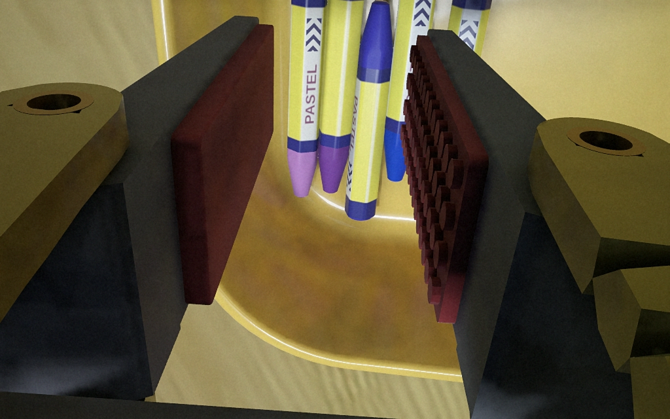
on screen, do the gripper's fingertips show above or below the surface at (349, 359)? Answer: In the image, the gripper's fingertips are above the surface at (349, 359).
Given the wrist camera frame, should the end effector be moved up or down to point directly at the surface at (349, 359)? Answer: Down.
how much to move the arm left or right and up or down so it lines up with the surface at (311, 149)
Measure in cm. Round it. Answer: 1 centimeter left; 4 centimeters down.
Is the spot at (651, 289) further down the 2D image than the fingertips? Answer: Yes.
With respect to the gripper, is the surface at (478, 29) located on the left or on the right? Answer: Right.
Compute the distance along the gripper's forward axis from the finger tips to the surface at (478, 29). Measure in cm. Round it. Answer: 7 centimeters.
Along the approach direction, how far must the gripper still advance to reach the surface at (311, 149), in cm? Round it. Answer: 7 centimeters.
